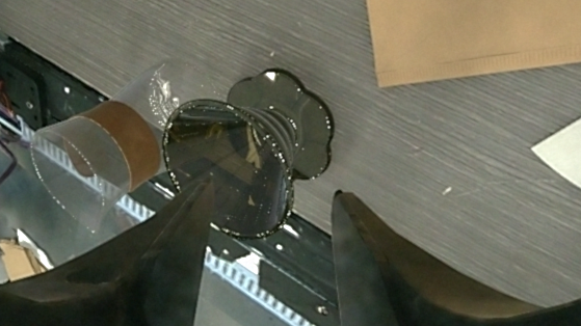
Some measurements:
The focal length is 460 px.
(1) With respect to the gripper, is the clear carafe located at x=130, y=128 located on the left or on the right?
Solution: left
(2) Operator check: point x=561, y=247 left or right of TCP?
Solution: right
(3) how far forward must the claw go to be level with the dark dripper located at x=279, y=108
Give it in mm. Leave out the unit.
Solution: 156
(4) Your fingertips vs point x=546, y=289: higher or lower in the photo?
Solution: higher
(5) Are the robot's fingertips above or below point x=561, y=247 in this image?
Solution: above
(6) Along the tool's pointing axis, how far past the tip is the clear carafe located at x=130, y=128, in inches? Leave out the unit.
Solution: 5.1
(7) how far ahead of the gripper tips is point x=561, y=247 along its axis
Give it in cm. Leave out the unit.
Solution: 5.9
